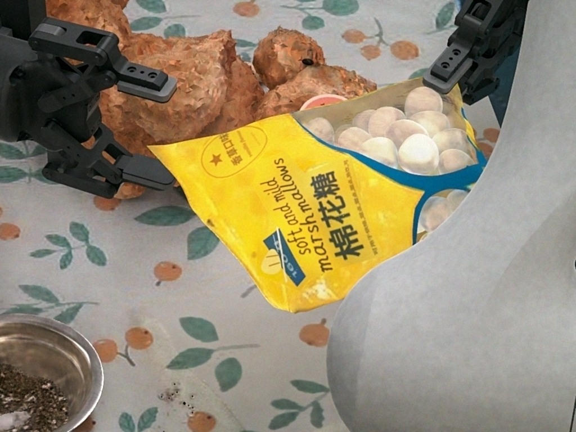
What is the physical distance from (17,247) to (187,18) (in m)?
0.348

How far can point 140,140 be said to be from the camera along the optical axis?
153.9 cm

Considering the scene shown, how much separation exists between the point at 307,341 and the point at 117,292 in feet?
0.519

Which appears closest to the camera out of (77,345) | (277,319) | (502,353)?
(502,353)

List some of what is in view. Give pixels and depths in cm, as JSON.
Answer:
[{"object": "steel bowl", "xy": [54, 354], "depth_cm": 141.5}]

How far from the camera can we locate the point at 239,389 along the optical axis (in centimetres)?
143.5

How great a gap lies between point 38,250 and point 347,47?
0.389m

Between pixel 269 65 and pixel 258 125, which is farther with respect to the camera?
pixel 269 65

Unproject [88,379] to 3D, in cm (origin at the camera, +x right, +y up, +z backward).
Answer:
(-14.6, -12.0, -138.4)

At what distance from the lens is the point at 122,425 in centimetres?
140.3

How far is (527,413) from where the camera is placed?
3.064ft

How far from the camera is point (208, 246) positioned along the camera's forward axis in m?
1.552

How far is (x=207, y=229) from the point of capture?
1.568 meters

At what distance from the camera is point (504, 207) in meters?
0.952

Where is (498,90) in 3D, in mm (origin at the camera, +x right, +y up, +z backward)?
(191, 114, -1728)

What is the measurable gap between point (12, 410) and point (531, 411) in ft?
1.885

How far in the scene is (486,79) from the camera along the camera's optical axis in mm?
1470

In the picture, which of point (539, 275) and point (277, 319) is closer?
point (539, 275)
